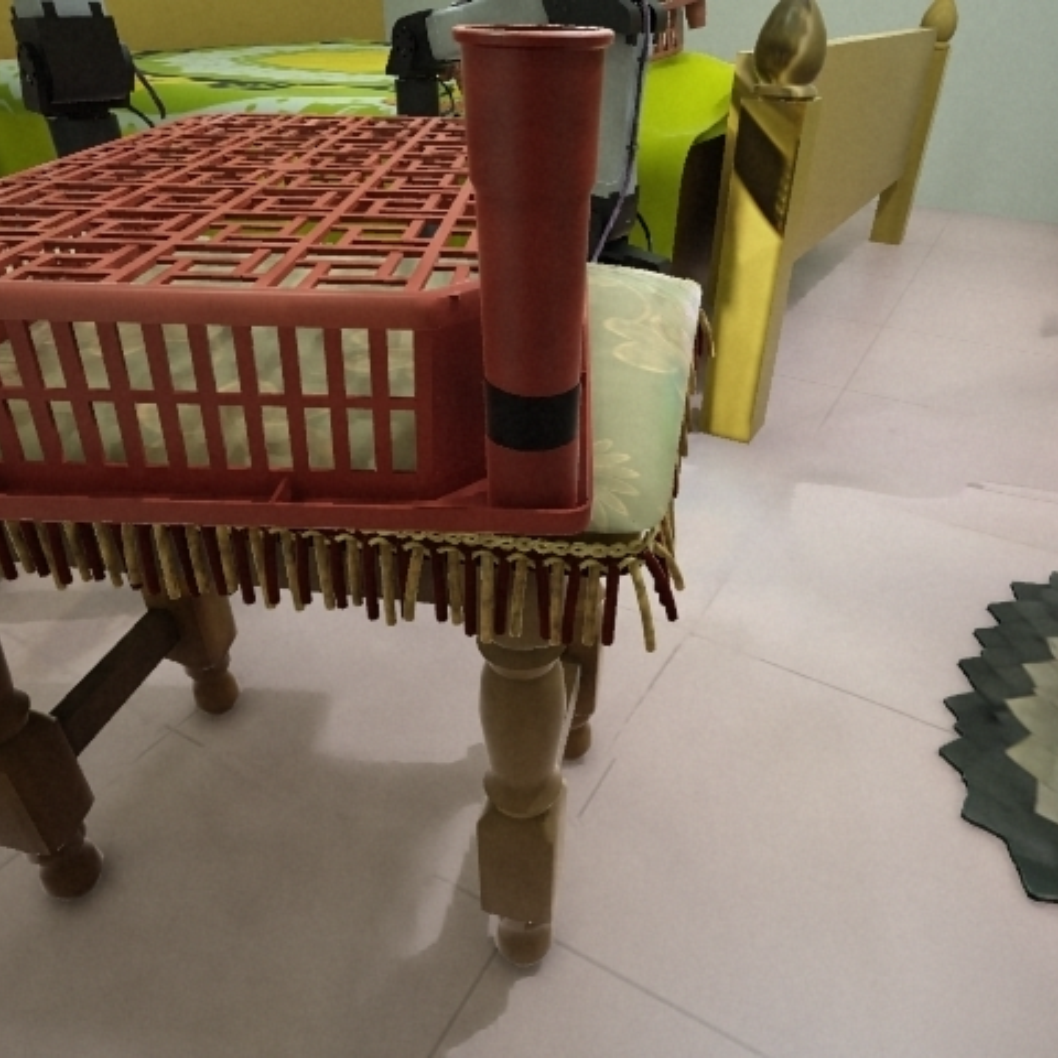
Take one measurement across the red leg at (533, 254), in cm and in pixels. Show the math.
Actual size ≈ 12.9 cm
Edges: (533, 24), (533, 451)
Apparent size = 451 - 24 = 427 px
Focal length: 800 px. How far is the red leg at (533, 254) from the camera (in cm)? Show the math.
Depth = focal length * actual size / apparent size = 800 * 12.9 / 427 = 24.2 cm
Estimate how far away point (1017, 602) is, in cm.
111.3
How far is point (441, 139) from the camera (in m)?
0.564
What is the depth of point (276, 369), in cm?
42.7
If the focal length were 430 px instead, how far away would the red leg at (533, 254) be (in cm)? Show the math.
Depth = focal length * actual size / apparent size = 430 * 12.9 / 427 = 13.0 cm
